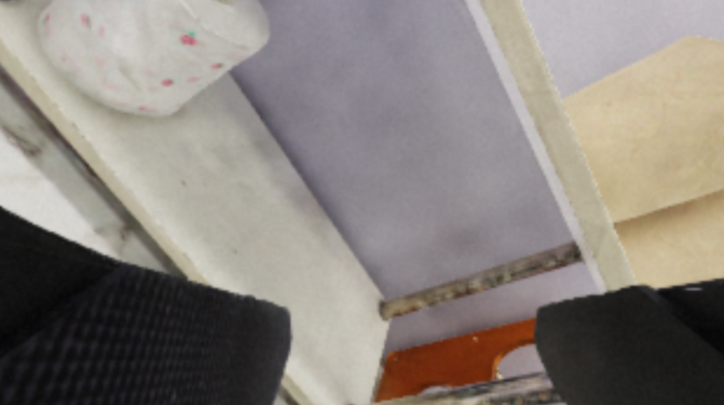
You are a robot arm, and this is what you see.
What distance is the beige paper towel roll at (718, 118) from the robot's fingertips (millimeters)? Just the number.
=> 233
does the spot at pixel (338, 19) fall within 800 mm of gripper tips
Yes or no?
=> Yes
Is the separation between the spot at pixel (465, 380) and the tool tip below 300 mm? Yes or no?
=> No
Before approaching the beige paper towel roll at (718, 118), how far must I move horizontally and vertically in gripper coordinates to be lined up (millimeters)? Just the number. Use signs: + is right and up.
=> 189, 28
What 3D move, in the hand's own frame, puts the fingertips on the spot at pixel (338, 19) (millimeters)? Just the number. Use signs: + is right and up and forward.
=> -59, 106, 346
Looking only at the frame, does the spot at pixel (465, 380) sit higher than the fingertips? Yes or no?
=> No
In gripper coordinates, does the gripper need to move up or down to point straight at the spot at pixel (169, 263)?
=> down
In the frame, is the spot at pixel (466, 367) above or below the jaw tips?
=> Below
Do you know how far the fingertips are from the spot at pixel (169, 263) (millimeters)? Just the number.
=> 325
